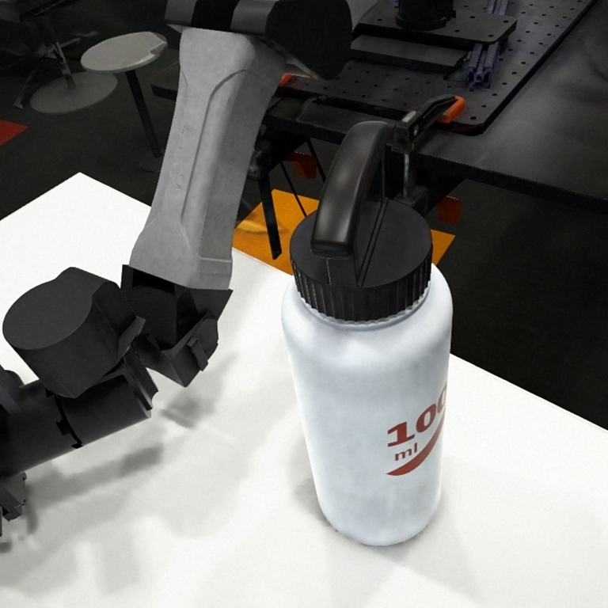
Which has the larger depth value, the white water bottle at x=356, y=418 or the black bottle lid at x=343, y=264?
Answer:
the white water bottle
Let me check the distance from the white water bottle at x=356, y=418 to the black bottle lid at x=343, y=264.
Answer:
99 mm
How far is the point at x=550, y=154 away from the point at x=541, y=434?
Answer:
265 mm
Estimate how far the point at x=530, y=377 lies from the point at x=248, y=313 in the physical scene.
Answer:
968 mm
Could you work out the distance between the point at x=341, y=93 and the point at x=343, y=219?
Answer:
495 mm
